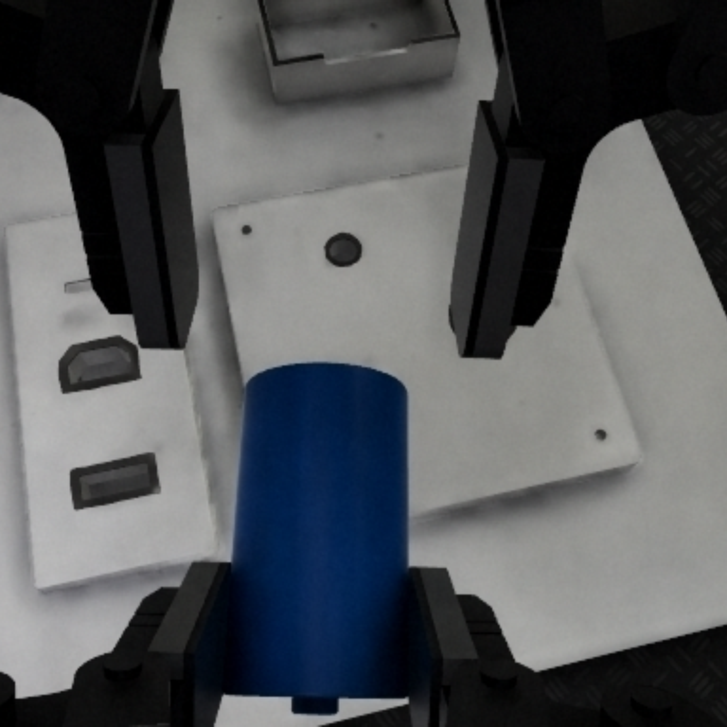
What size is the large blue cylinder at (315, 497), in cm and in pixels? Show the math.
Physical size ≈ 6.2 cm
Edge pixels: (315, 362), (315, 715)
Apparent size = 715 - 362 = 353 px
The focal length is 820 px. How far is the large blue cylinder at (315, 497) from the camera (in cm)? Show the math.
Distance = focal length · physical size / apparent size = 820 · 6.2 / 353 = 14.4 cm
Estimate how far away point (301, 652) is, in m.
0.133
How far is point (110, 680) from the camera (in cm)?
10.4
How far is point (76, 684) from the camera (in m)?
0.103
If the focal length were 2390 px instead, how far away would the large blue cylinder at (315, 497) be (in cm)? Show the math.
Distance = focal length · physical size / apparent size = 2390 · 6.2 / 353 = 42.0 cm
